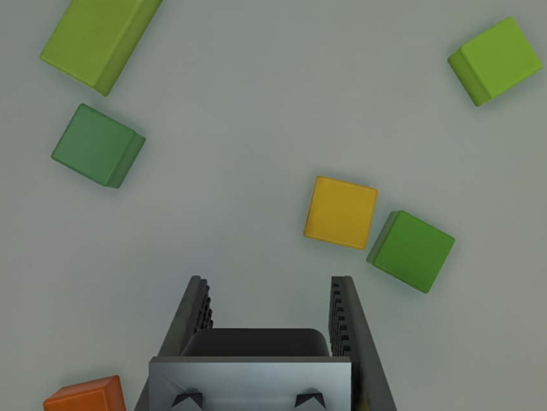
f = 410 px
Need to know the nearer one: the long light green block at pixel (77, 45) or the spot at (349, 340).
spot at (349, 340)
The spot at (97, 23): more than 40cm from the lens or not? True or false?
False.
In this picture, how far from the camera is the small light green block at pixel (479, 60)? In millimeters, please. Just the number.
186
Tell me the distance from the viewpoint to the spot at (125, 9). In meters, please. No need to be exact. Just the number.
0.19
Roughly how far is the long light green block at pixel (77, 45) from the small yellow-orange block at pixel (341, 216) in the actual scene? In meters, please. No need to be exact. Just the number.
0.14
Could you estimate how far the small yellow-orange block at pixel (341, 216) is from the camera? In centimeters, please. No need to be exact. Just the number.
18
